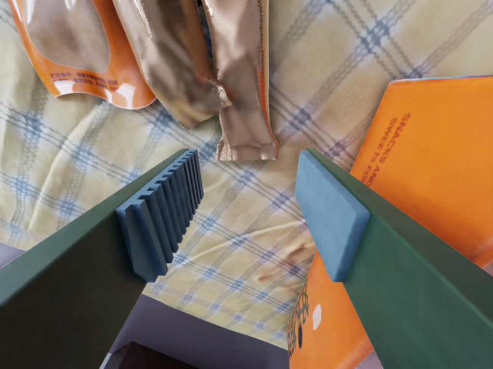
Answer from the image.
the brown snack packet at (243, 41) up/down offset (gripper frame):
5 cm up
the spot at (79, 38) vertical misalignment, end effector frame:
6 cm up
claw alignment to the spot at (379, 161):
6 cm to the right; 0 cm up
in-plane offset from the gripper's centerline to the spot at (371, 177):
6 cm to the right; 0 cm down
